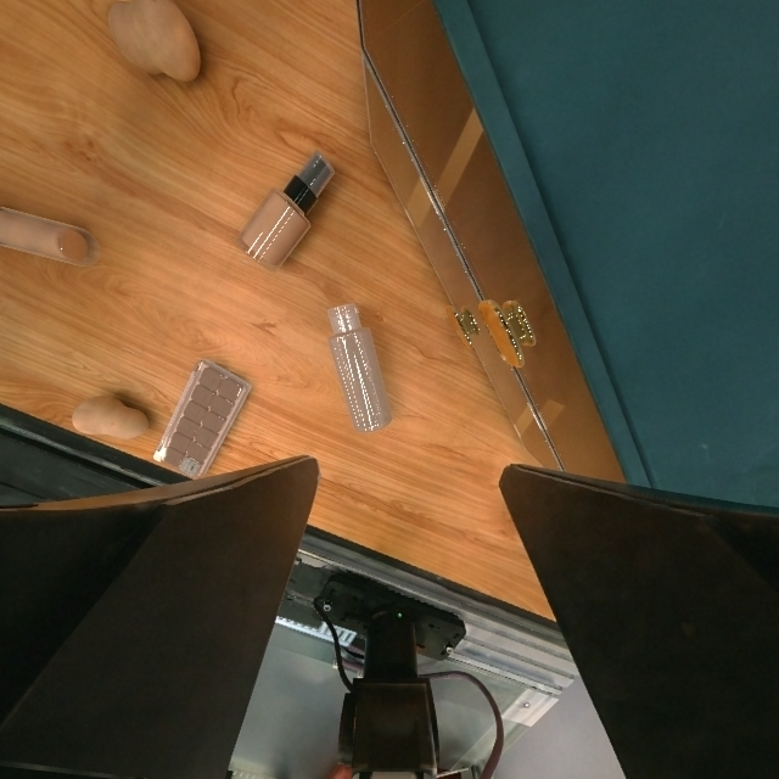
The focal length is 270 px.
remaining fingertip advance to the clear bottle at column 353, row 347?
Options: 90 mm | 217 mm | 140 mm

140 mm

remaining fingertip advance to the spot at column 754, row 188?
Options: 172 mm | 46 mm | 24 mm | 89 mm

46 mm

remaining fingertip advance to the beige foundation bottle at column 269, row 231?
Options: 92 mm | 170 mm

170 mm

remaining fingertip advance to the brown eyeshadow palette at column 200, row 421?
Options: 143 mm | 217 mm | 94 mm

143 mm

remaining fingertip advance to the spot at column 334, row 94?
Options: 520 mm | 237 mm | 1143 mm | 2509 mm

237 mm

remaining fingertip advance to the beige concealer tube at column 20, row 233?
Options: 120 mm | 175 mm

175 mm

